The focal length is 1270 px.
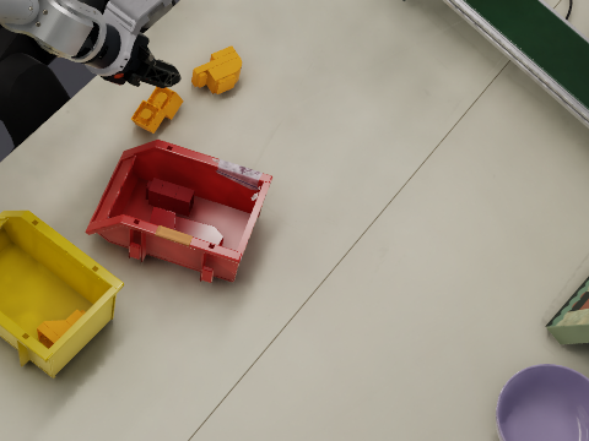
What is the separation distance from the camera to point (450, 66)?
65.83 inches

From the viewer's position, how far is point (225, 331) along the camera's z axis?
4.719 feet

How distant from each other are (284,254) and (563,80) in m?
0.43

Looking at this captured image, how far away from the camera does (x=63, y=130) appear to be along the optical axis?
1.55 metres

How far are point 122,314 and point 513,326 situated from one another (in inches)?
17.86

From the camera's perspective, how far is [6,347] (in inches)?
55.12

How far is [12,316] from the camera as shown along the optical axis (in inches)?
55.73

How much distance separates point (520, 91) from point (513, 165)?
12.1 cm

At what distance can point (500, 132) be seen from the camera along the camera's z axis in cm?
162.5

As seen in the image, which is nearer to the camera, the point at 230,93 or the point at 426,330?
the point at 426,330

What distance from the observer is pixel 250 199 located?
149.3cm

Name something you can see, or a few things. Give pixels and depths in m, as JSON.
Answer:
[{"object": "green conveyor belt", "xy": [533, 41], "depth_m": 1.627}, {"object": "orange block", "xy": [156, 108], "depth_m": 1.550}, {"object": "red bin", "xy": [129, 223], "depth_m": 1.410}, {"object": "yellow bin", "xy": [11, 301], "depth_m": 1.425}]

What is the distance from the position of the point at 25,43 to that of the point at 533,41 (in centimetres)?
68.2

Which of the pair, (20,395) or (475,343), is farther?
(475,343)

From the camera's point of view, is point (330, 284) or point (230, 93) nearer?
point (330, 284)

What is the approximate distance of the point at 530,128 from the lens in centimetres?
163.4

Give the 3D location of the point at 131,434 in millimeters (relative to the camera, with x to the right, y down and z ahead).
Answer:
(-174, 230, 1364)

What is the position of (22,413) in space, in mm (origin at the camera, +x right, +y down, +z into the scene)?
(-291, 207, 1363)
